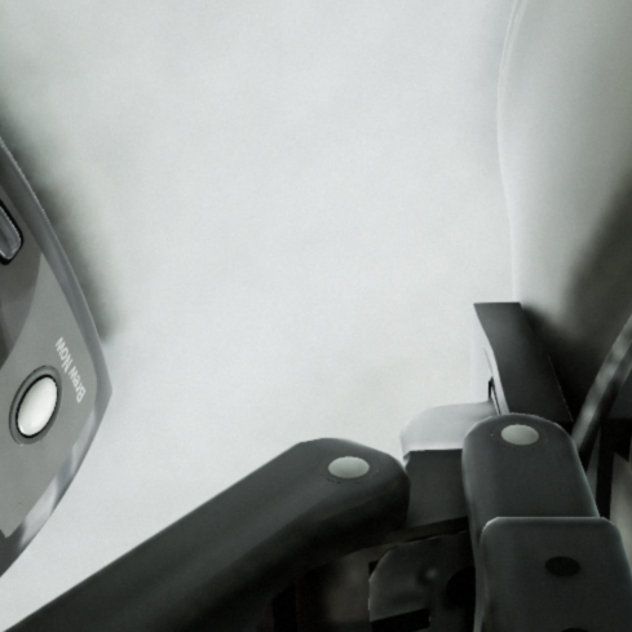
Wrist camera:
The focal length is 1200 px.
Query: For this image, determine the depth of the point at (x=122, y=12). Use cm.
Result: 20.3 cm, roughly.
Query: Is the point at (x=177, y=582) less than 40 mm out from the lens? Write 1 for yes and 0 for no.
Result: 0
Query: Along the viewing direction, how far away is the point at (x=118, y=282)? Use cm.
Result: It's roughly 24.3 cm from the lens.
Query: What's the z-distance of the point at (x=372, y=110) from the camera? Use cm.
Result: It's about 22.3 cm away.
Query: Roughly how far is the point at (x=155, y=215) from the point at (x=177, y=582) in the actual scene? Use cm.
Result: My estimate is 13.9 cm.
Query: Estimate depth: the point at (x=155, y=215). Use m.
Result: Approximately 0.232 m.
